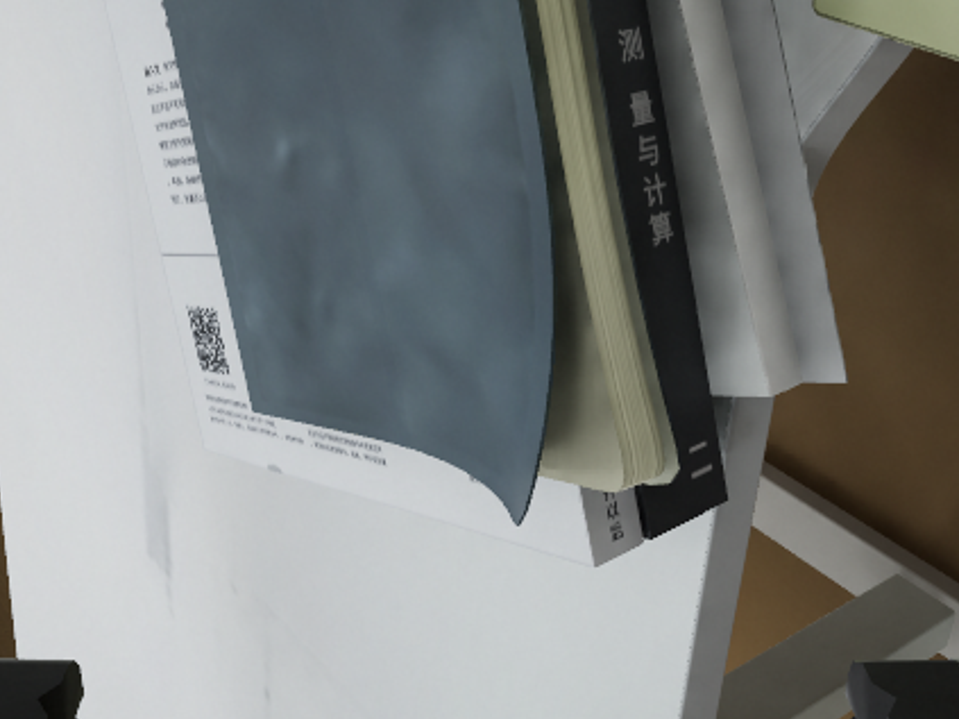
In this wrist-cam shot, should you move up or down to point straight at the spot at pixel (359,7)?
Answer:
Up.
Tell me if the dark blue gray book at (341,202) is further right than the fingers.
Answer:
No.
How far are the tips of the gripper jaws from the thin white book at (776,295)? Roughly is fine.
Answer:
16cm.
